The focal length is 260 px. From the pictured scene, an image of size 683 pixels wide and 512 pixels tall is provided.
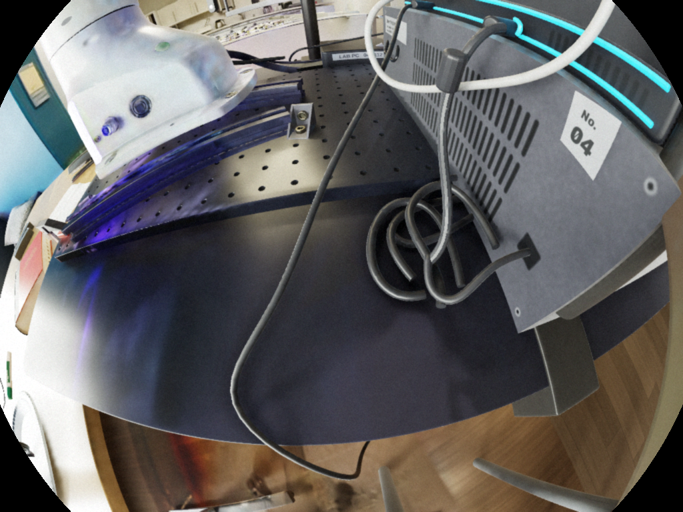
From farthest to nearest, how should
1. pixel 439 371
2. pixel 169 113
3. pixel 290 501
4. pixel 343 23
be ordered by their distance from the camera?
pixel 343 23
pixel 290 501
pixel 169 113
pixel 439 371

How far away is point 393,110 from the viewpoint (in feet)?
0.76

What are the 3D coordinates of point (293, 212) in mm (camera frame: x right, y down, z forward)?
(-35, -32, 183)

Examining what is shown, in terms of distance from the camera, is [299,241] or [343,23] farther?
[343,23]

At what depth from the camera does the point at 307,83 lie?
295 millimetres

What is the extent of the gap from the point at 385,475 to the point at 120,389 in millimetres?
789

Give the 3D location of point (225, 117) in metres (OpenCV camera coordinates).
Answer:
(-0.143, -0.171, 0.262)

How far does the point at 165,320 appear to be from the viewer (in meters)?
0.14

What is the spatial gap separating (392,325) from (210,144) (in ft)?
0.68

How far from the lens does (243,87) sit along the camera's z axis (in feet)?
0.62

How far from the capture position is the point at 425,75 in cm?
18.0

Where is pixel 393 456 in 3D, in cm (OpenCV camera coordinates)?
(18.3, 70.1, 69.4)

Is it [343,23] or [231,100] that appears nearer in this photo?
[231,100]

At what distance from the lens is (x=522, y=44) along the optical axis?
0.08 meters

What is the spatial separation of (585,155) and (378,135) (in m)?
0.17

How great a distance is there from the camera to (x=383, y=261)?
155mm

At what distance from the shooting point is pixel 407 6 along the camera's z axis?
13.4 cm

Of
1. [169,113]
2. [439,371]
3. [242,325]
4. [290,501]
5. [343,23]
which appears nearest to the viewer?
[439,371]

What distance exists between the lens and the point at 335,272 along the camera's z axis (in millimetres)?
154

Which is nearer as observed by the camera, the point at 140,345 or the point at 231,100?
the point at 140,345

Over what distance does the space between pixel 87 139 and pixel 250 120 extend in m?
0.17

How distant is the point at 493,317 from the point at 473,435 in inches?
36.42

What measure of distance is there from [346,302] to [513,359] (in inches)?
4.10
